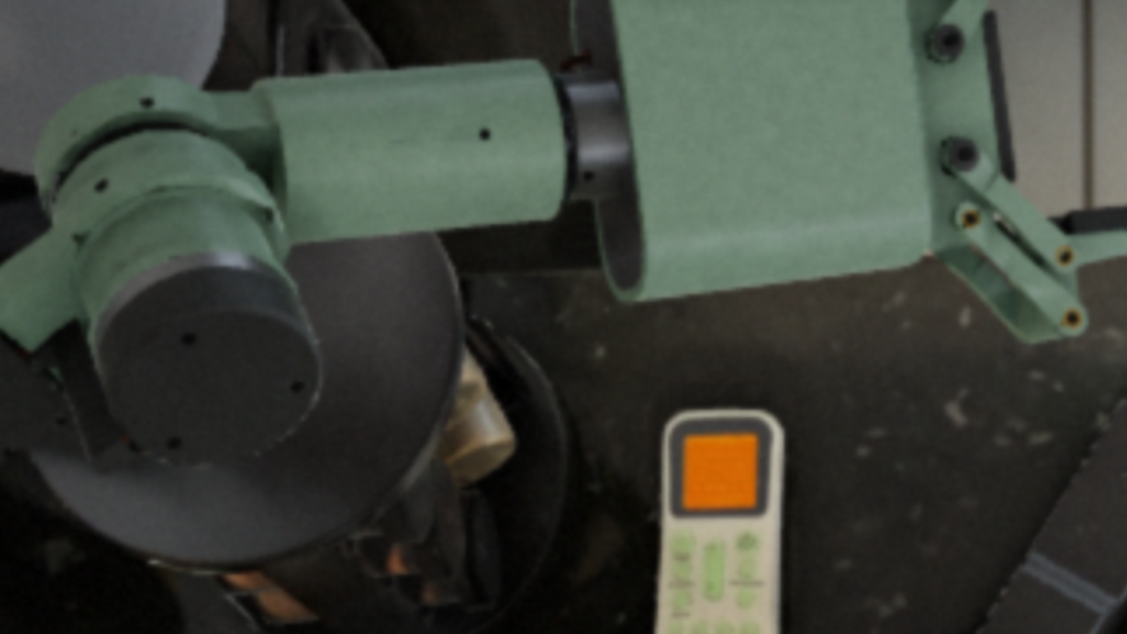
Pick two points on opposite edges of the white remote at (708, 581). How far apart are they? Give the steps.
True size ≈ 5.1 cm
Edges: (658, 579), (779, 585)
Apparent size = √((779 - 658)² + (585 - 579)²) = 121 px
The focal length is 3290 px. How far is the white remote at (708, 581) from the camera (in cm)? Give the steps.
Distance from the camera = focal length × true size / apparent size = 3290 × 5.1 / 121 = 138.7 cm
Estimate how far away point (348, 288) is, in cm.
121.7
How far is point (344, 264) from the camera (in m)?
1.220
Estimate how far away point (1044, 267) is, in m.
1.019
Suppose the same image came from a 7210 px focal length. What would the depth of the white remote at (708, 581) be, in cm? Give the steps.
Distance from the camera = focal length × true size / apparent size = 7210 × 5.1 / 121 = 303.9 cm
